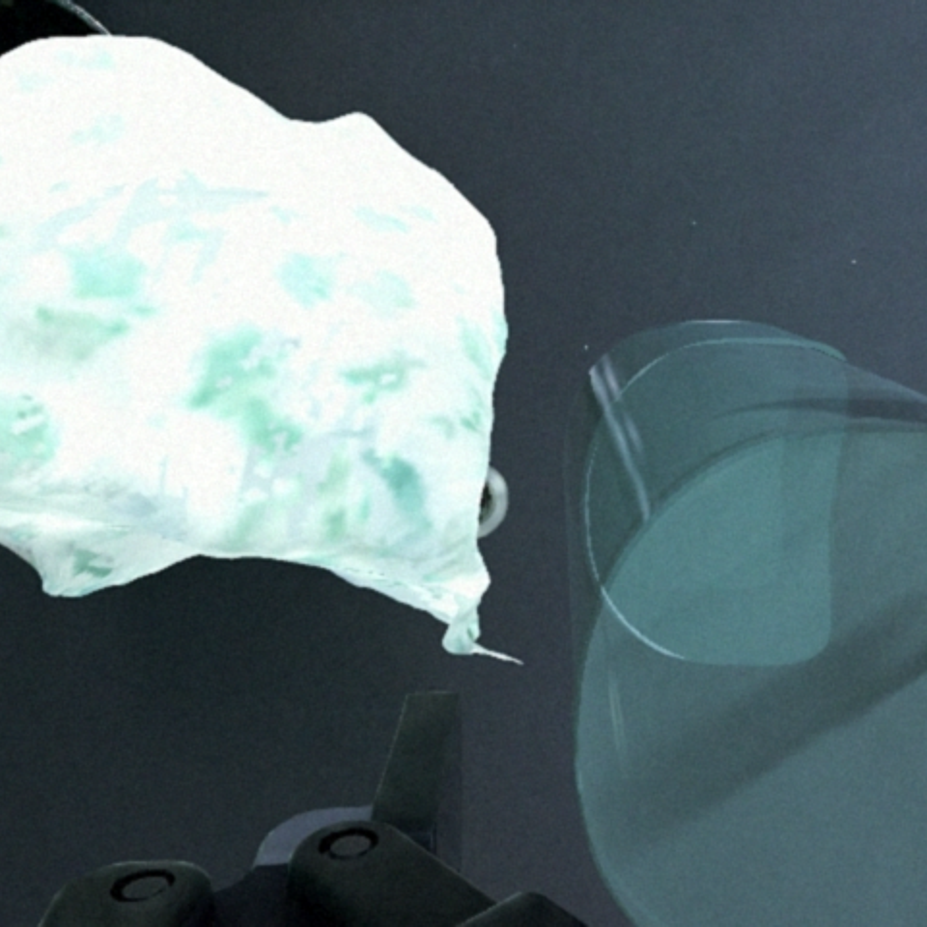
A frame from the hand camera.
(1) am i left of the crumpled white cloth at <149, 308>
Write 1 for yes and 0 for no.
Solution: 0
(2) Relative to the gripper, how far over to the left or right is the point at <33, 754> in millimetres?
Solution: 210 millimeters to the left
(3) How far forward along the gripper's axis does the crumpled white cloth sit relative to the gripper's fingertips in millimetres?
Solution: 29 millimeters
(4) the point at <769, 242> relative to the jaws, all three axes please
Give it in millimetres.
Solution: 45 millimeters to the right / 68 millimeters up / 213 millimeters forward
